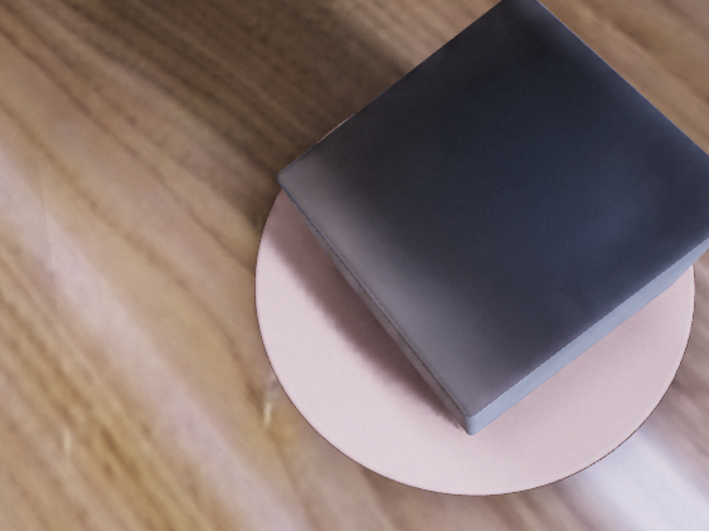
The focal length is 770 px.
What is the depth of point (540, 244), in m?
0.12
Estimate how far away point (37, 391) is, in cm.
20.0
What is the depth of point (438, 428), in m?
0.17
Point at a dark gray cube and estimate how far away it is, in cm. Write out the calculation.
Location: (456, 176)
Edge pixels: (370, 310), (644, 97)
Span in the image = sqrt((644 - 370)^2 + (310 - 97)^2) = 347 px
True span ≈ 5.6 cm
Distance from the camera = focal length * true span / span in the image = 770 * 5.6 / 347 = 12.4 cm
